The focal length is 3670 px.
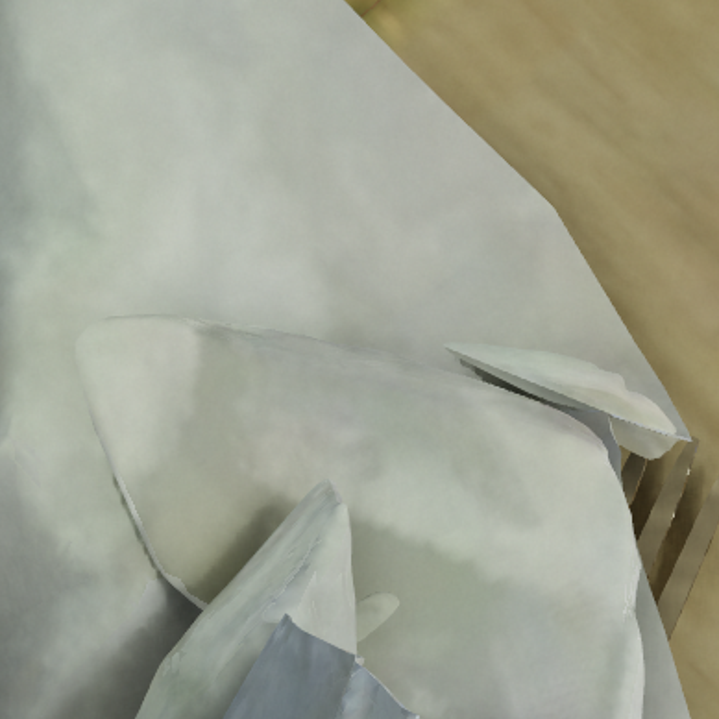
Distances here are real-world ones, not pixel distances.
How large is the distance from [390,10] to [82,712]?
13.5 centimetres

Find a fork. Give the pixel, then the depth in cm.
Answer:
(695, 555), 53.1 cm

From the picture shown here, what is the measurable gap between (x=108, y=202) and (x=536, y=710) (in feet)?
0.31

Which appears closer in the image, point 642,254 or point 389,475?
point 389,475

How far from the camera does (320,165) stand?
521 mm

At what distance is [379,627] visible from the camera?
19.03 inches

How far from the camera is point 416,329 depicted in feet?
1.70

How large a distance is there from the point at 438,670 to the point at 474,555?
1.6 centimetres

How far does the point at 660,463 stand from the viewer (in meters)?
0.54

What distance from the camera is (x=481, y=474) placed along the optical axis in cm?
49.0

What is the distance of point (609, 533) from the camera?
1.593ft

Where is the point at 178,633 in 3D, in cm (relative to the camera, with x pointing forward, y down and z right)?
(49.6, 3.7, -2.5)

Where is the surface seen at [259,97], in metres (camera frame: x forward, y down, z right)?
(0.519, -0.037, -0.014)

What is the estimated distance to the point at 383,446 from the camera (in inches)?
19.38

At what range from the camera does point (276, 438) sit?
1.619 feet

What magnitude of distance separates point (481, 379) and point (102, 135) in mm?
63

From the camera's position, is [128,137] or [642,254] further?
[642,254]
